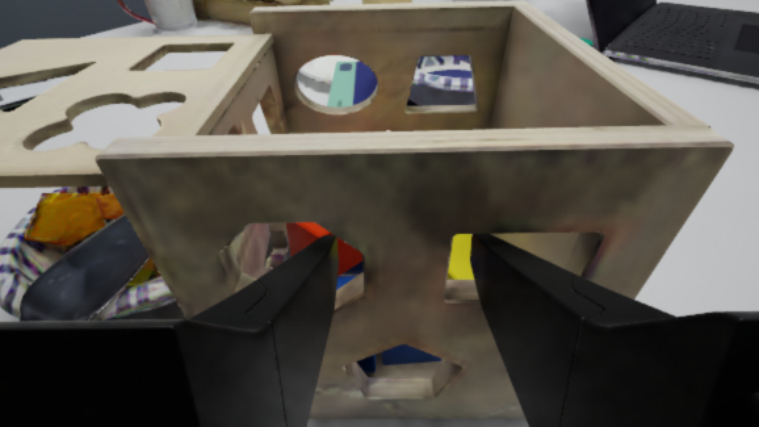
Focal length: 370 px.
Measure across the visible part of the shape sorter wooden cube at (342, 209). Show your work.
Physical span ≈ 19.1 cm
Endpoints: (339, 5), (347, 419)
Span in pixels = √((347 - 339)² + (419 - 5)²) = 414 px
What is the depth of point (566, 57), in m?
0.130
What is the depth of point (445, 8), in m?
0.181
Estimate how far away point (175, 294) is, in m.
0.111
